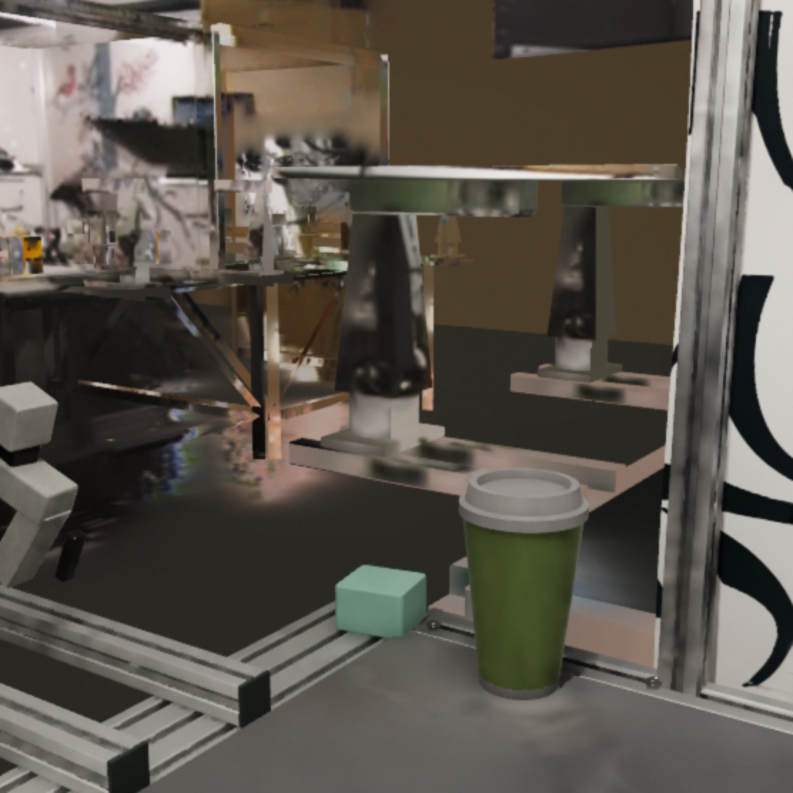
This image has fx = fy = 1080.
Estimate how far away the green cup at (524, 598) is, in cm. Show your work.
Physical size ≈ 16.2 cm
Edge pixels: (524, 468), (524, 699)
Apparent size = 699 − 468 = 231 px
Distance = focal length × physical size / apparent size = 1080 × 16.2 / 231 = 75.7 cm
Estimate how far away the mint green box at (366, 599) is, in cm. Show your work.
Physical size ≈ 7.9 cm
Edge pixels: (335, 595), (426, 608)
Apparent size = √((426 − 335)² + (608 − 595)²) = 92 px
Distance = focal length × physical size / apparent size = 1080 × 7.9 / 92 = 92.7 cm
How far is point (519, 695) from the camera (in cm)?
74.9
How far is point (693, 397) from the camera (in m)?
0.742
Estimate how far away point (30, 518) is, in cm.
71.1
